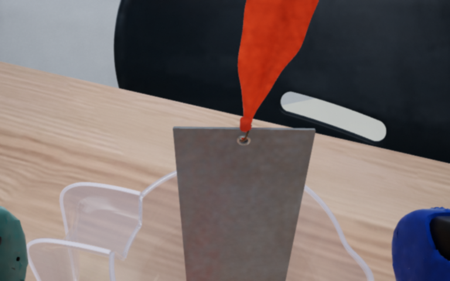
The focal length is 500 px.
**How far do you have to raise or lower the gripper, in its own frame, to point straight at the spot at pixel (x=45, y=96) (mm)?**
52 mm down

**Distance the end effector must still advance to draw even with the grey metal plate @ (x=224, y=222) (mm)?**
77 mm

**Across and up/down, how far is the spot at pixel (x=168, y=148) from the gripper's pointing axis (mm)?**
38 mm left and 76 mm down

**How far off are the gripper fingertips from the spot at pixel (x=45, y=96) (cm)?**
32.6 cm

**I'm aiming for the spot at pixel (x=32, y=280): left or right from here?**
Left

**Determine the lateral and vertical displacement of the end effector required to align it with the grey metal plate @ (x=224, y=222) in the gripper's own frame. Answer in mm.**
2 mm right and 42 mm down

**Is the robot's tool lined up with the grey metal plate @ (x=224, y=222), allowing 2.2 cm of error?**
Nope

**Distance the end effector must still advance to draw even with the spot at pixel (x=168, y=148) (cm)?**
24.2 cm

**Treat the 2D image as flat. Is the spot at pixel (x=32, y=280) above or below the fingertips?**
Below

